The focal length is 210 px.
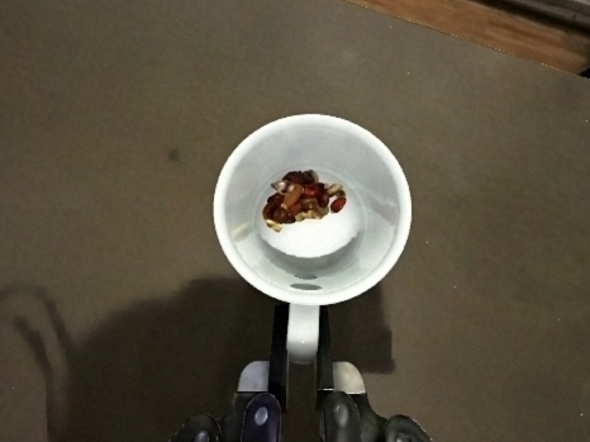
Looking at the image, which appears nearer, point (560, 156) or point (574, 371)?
point (574, 371)

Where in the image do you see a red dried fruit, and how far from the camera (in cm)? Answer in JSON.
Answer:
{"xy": [314, 191], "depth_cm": 15.5}

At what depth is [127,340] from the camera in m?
0.169

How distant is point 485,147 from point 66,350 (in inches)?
15.13

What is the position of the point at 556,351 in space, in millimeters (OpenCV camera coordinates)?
(198, 98, 157)

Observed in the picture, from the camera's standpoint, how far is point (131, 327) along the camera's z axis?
0.171 metres

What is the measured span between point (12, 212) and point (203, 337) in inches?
7.72

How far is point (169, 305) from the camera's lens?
173 mm

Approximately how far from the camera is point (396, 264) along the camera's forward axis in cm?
17.3

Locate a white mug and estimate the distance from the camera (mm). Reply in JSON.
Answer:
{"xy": [376, 198], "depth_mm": 123}

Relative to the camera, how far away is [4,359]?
6.67 inches

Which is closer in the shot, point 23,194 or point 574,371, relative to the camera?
point 574,371

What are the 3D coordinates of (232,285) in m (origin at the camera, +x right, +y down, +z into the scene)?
(-0.049, 0.051, 0.174)

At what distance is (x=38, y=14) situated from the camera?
0.771ft

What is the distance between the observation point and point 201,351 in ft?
0.544

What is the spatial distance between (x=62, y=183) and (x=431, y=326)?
33.0 cm

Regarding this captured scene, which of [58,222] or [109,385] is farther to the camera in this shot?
[58,222]

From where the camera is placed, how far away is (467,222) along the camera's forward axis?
7.00 inches

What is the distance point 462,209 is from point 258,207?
0.174m
